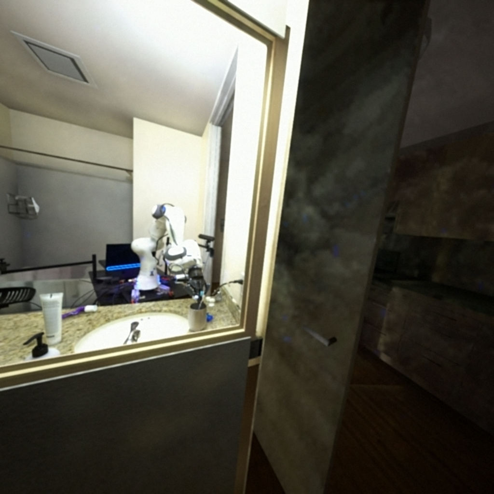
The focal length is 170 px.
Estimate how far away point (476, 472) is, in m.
1.021
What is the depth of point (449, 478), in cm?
98.2
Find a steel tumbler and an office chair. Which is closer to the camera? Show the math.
Steel tumbler: pixel (198, 321), depth ≈ 76.1 cm
Office chair: pixel (28, 299), depth ≈ 153.7 cm
Compare the depths: 76.1 < 153.7
Answer: steel tumbler
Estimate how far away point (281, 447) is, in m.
0.881
